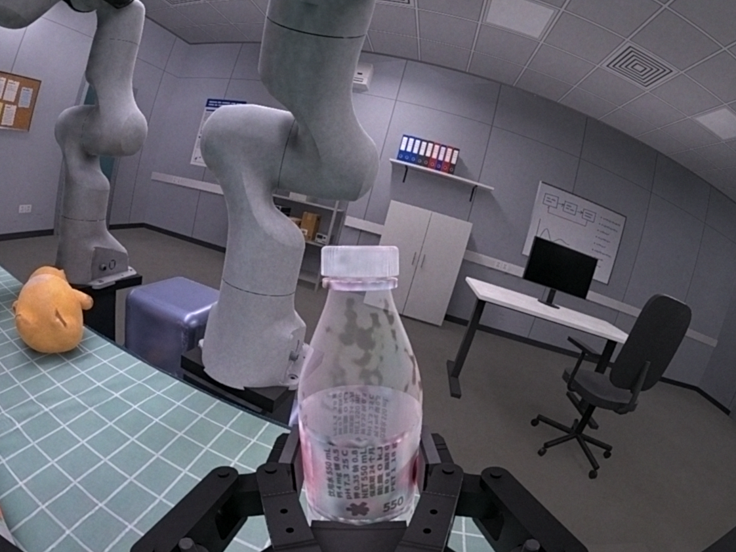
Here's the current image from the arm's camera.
Looking through the camera, the yellow plush toy @ 48,293 is about 33.9 centimetres away.
The segment joining the yellow plush toy @ 48,293 and pixel 652,316 has a length of 210.8 centimetres.
The distance between the lens and pixel 634,376 is 143.8 centimetres.
